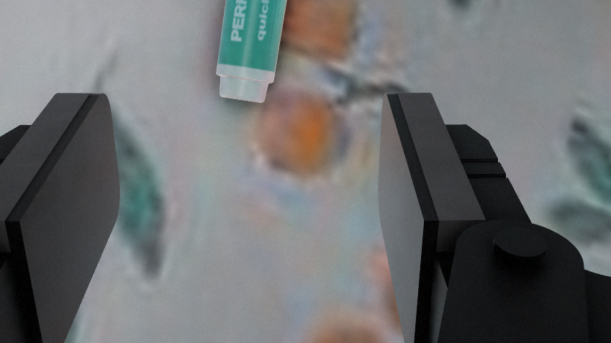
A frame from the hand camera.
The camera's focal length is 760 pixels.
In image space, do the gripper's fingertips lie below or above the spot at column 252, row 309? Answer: Above.
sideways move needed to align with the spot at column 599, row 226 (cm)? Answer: 8.8 centimeters right.
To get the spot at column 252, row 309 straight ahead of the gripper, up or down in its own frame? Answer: Down.
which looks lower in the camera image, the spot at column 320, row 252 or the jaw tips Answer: The spot at column 320, row 252.
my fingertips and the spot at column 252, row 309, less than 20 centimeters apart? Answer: Yes.
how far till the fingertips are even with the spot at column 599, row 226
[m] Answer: 0.071 meters.
